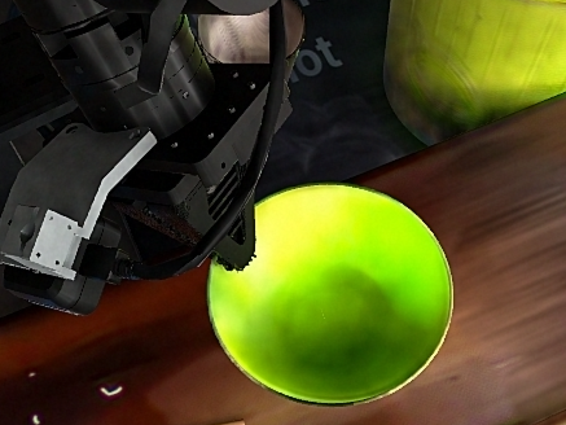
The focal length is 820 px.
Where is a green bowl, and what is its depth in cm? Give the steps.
Location: (337, 305)
Opposite edges: (260, 385), (403, 205)
Size in the image = sqrt((403 - 260)^2 + (385 - 205)^2) = 230 px
Physical size ≈ 12.0 cm
Depth = focal length * physical size / size in the image = 820 * 12.0 / 230 = 42.8 cm
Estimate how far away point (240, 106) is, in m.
0.333
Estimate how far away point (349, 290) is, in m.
0.449
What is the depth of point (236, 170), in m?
0.393
